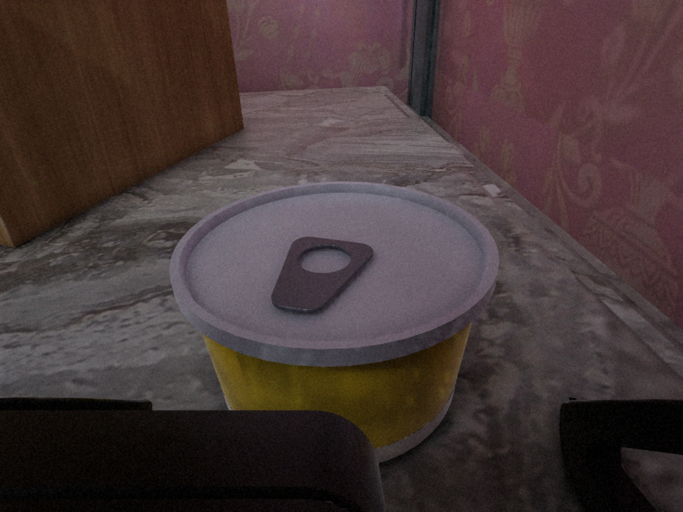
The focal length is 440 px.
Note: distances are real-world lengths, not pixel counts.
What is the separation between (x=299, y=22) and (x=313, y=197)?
0.442m

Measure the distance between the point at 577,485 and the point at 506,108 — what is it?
0.323 meters

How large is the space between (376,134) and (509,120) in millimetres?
110

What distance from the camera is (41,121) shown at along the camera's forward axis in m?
0.198

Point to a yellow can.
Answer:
(379, 305)

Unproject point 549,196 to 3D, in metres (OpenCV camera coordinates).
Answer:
(0.144, -0.041, 0.306)

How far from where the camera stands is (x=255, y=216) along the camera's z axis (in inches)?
4.84

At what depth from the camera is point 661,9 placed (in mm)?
203

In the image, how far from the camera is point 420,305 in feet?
0.283

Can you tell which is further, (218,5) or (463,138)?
(463,138)

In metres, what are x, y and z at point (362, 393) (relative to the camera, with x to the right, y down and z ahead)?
(0.004, 0.026, 0.084)

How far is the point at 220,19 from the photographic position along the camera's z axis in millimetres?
308

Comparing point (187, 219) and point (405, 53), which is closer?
point (187, 219)

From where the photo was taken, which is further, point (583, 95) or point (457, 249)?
point (583, 95)

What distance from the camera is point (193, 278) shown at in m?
0.097

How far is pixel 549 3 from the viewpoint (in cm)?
28.7

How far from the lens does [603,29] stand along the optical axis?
0.790ft

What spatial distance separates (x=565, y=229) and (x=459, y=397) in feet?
0.706
